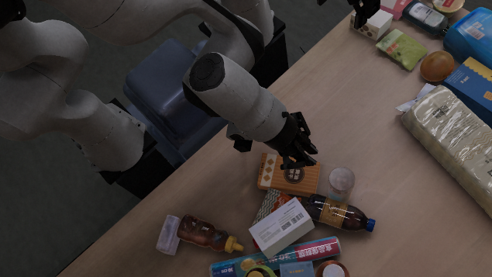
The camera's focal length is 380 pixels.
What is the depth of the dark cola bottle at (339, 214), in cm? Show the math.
True span: about 13.9 cm
Endpoints: (306, 203), (367, 224)
Span in the image = sqrt((367 - 306)^2 + (224 - 203)^2) = 65 px
Depth = focal length * true span / span in the image = 380 * 13.9 / 65 = 81.3 cm
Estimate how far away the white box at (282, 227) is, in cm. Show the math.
True span: about 12.5 cm
Endpoints: (258, 244), (306, 211)
Span in the image = sqrt((306 - 258)^2 + (244 - 211)^2) = 58 px
Depth = focal length * true span / span in the image = 380 * 12.5 / 58 = 81.9 cm
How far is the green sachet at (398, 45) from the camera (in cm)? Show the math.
True span: about 10.5 cm
Endpoints: (385, 36), (418, 59)
Span in the image = sqrt((418 - 385)^2 + (59 - 36)^2) = 40 px
Depth = focal length * true span / span in the image = 380 * 10.5 / 40 = 99.8 cm
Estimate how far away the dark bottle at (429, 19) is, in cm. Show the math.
True span: about 11.3 cm
Endpoints: (406, 6), (443, 28)
Span in the image = sqrt((443 - 406)^2 + (28 - 6)^2) = 43 px
Depth = focal length * true span / span in the image = 380 * 11.3 / 43 = 99.9 cm
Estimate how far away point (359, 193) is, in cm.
90.1
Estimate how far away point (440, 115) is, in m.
0.859
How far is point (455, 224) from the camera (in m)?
0.838
